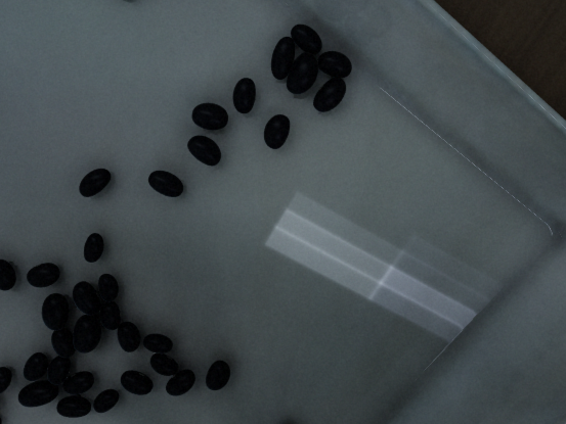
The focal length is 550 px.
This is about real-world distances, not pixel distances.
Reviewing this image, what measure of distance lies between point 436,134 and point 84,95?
3.43 inches

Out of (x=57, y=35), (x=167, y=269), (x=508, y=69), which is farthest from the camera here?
(x=167, y=269)

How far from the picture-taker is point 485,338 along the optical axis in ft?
0.51

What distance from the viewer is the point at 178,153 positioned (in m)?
0.14

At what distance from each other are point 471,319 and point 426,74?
2.97 inches

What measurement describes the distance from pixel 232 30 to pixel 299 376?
97mm

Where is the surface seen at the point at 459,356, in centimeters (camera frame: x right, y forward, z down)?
(5.0, 16.0, 4.1)

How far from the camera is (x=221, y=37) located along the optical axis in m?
0.13

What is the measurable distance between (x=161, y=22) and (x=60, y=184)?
0.05 m

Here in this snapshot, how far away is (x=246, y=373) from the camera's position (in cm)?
15.9

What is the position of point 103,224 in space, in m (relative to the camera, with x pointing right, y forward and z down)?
(-0.046, 0.142, 0.003)

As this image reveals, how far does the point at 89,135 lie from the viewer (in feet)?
0.44

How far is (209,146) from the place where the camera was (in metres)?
0.13

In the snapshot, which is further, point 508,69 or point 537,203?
point 537,203

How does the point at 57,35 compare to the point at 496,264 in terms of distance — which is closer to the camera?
the point at 57,35

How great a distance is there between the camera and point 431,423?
6.19 inches

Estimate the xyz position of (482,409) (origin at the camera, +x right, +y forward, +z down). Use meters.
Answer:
(0.053, 0.148, 0.052)

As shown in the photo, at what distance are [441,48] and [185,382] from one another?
0.11 metres

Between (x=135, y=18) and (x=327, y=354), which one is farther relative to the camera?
(x=327, y=354)

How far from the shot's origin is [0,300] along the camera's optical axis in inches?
5.75

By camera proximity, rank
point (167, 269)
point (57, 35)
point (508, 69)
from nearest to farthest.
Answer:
1. point (508, 69)
2. point (57, 35)
3. point (167, 269)

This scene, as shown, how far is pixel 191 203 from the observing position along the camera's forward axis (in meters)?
0.14

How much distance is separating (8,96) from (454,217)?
0.380 ft
